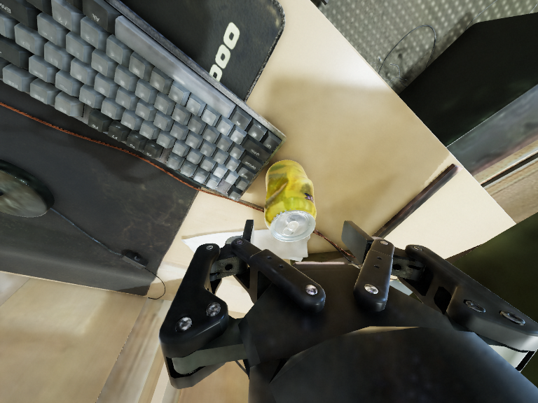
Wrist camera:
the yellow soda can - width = 61mm
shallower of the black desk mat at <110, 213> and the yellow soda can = the yellow soda can
